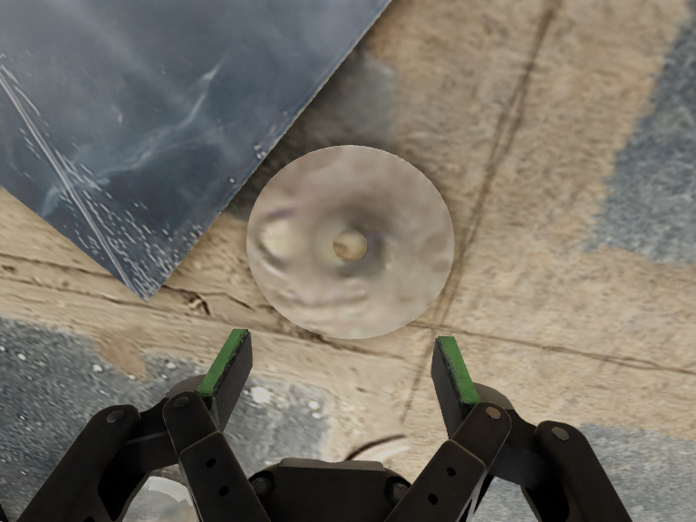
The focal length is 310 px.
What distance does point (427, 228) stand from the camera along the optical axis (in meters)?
0.145

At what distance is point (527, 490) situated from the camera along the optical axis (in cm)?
10.2

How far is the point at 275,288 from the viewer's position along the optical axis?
0.160 meters

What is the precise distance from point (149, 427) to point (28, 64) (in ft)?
0.506

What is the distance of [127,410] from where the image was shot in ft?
0.332

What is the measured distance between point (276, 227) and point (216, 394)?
0.243 feet

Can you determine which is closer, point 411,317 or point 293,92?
point 293,92

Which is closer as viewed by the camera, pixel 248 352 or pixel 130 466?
pixel 130 466

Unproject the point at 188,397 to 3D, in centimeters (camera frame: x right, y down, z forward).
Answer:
(-5.4, 4.7, 10.7)

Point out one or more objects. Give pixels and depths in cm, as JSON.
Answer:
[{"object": "disc", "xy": [421, 224], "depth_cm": 14.4}]

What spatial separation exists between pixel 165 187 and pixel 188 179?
12mm

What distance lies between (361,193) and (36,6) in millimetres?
146

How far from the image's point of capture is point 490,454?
0.090 metres

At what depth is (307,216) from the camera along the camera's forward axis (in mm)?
149

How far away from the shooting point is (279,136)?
0.422ft

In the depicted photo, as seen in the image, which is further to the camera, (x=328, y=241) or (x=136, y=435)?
(x=328, y=241)

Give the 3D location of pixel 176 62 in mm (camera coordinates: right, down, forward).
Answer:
(-68, -79, 124)

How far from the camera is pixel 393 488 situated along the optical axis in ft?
0.276
